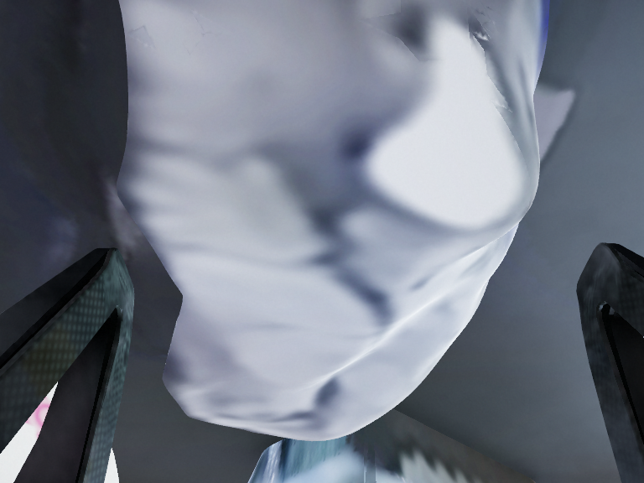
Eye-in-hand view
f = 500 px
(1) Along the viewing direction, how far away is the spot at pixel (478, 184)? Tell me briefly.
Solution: 9.6 cm or so.
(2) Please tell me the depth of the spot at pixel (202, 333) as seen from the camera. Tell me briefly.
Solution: 14.6 cm or so.
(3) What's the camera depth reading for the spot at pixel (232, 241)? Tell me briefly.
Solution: Somewhere near 11.8 cm.
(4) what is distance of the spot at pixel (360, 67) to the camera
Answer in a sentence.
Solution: I'd estimate 9.4 cm.
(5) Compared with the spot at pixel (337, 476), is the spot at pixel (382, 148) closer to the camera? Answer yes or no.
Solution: yes
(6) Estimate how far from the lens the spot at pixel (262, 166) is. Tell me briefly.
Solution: Roughly 10.4 cm from the viewpoint.
